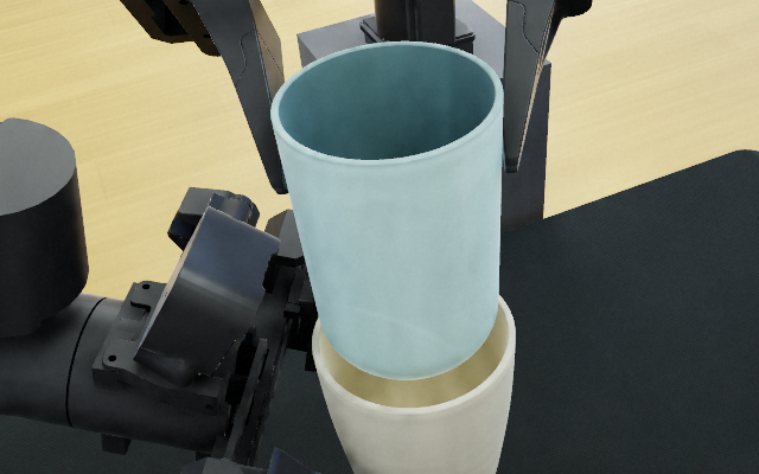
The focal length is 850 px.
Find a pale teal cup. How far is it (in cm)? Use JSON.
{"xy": [374, 209], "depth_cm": 24.3}
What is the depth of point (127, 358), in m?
0.33
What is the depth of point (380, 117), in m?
0.30
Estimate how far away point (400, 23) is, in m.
0.58
